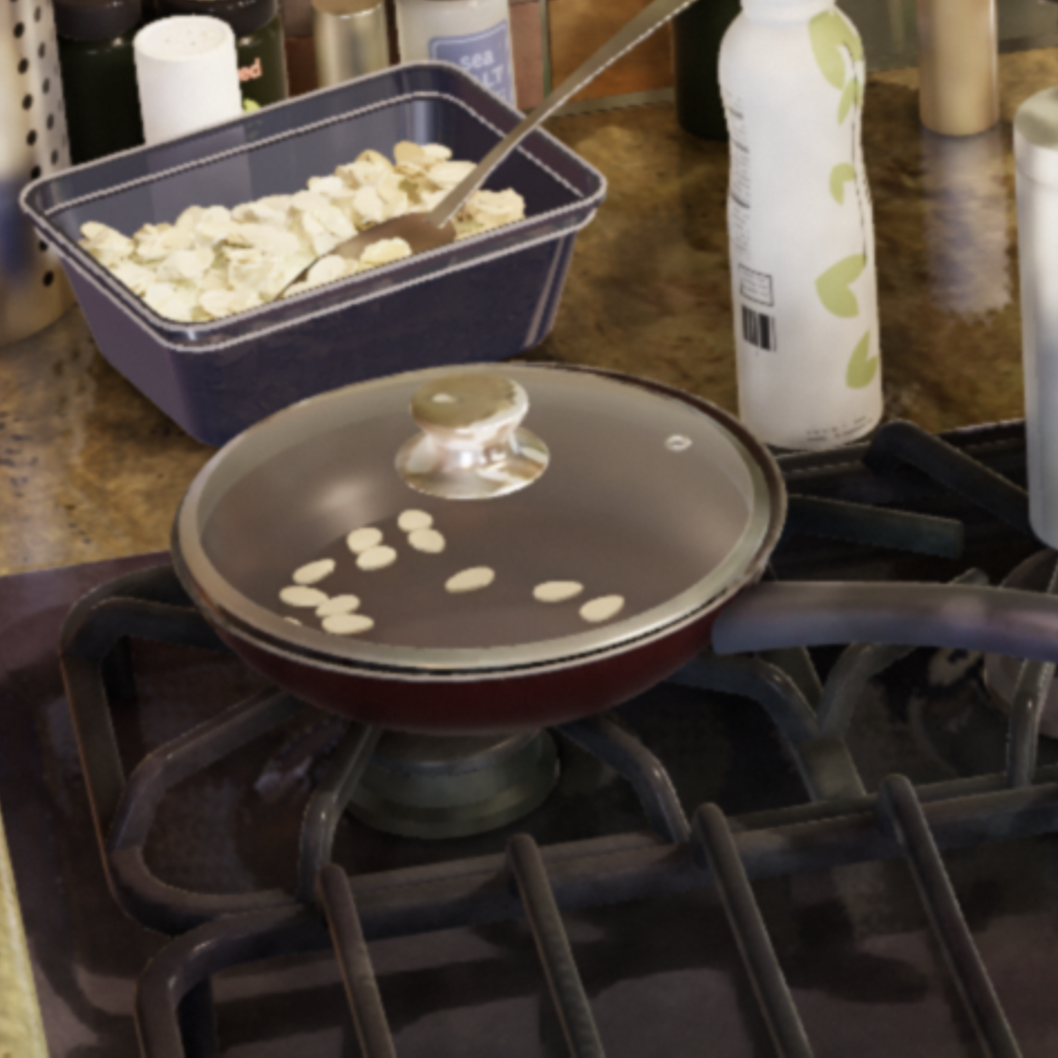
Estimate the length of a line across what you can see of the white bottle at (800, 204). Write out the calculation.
Actual size ≈ 5.1 cm
Opposite edges: (727, 209), (869, 200)
Apparent size = sqrt((869 - 727)^2 + (209 - 200)^2) = 142 px
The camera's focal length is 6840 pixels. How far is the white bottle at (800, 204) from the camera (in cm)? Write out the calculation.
Distance = focal length * actual size / apparent size = 6840 * 5.1 / 142 = 245.7 cm
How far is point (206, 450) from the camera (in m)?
2.489
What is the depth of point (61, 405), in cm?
252.4
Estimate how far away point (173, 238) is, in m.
2.541
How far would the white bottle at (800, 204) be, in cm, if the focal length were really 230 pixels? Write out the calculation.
Distance = focal length * actual size / apparent size = 230 * 5.1 / 142 = 8.3 cm
